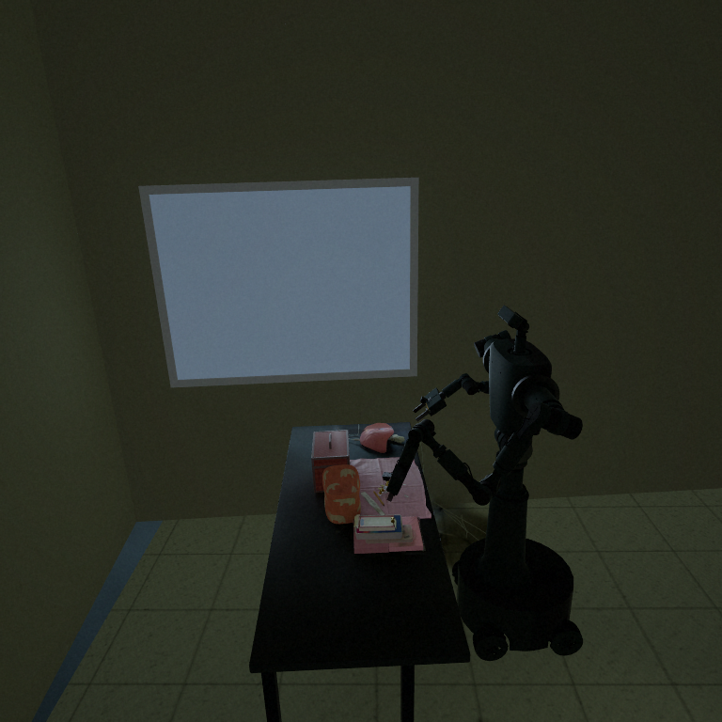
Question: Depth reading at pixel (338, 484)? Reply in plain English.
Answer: About 2.20 m.

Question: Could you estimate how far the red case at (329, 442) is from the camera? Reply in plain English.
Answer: That's 2.24 m.

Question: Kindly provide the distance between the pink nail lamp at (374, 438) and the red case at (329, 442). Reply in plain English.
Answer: Estimated: 0.34 m.

